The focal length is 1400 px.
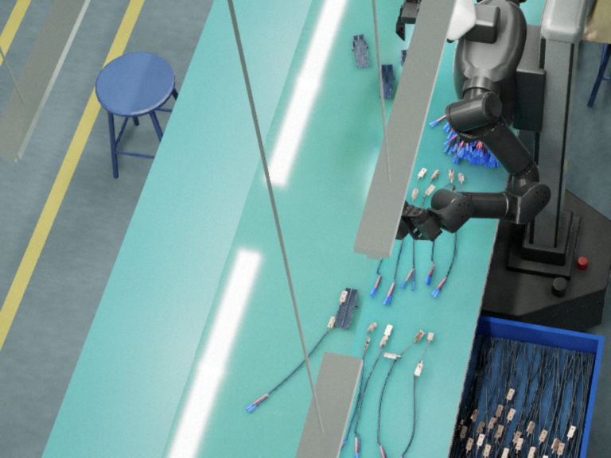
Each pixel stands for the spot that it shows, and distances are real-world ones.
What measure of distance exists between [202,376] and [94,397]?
0.326 metres

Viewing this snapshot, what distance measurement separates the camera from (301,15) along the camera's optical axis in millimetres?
4879

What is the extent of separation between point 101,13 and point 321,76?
1640mm

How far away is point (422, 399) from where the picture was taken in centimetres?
403.2

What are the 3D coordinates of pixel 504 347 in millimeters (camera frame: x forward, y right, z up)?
(4365, 621, -368)

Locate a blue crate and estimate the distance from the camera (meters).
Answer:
[519,330], 4.318 meters

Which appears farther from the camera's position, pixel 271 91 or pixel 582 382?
pixel 271 91

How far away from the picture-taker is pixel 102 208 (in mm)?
5450

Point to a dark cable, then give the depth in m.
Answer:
[383,454], 3.922 m

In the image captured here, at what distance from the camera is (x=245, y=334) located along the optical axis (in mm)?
4208

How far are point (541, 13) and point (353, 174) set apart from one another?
906mm

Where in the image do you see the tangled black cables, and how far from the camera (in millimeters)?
(453,133), 4511 millimeters

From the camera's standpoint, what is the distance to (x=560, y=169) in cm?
430.2

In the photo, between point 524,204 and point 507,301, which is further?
point 507,301

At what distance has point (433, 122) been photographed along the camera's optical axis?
4556 millimetres

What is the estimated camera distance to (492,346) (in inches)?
171.74

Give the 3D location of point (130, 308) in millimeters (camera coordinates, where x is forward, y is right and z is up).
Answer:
(4297, -538, -245)

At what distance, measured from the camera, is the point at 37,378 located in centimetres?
506.8

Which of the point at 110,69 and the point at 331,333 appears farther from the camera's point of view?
the point at 110,69

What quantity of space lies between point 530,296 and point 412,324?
2.297 ft
